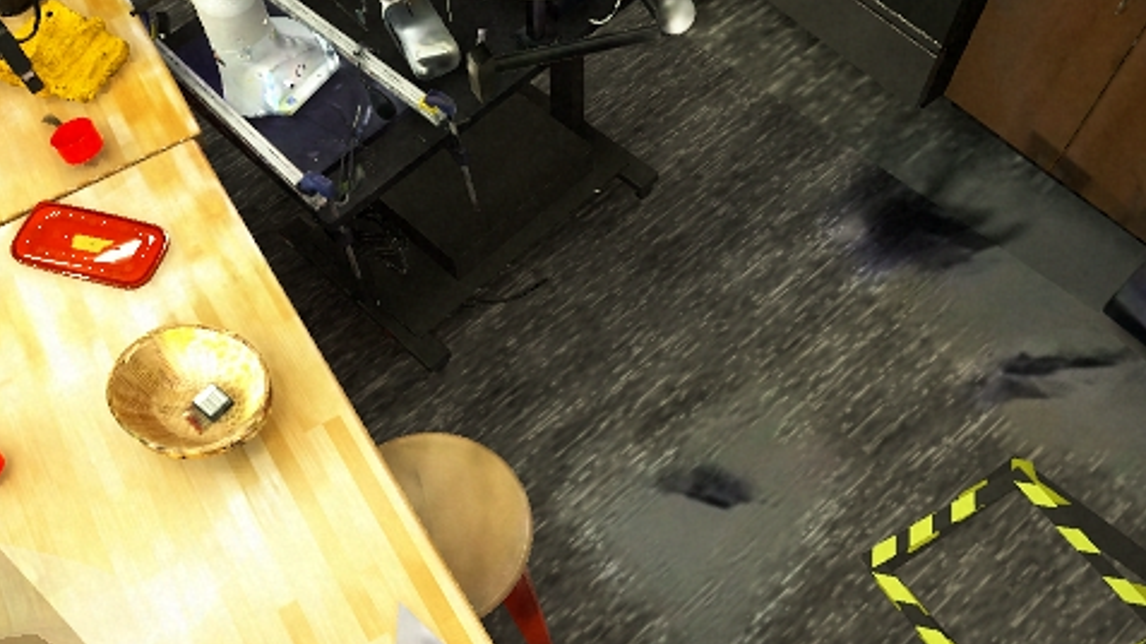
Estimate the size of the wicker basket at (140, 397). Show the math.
Actual size ~ 21.4 cm
Opposite edges: (105, 388), (268, 388)
Size in the image = 268 - 105 = 163 px
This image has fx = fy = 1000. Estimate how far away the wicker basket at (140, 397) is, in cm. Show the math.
Depth = focal length * actual size / size in the image = 1000 * 21.4 / 163 = 131.3 cm
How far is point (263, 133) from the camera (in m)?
1.820
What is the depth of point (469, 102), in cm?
183.3
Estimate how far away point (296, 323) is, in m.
1.408
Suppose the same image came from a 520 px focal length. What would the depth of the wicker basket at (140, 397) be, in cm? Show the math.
Depth = focal length * actual size / size in the image = 520 * 21.4 / 163 = 68.3 cm
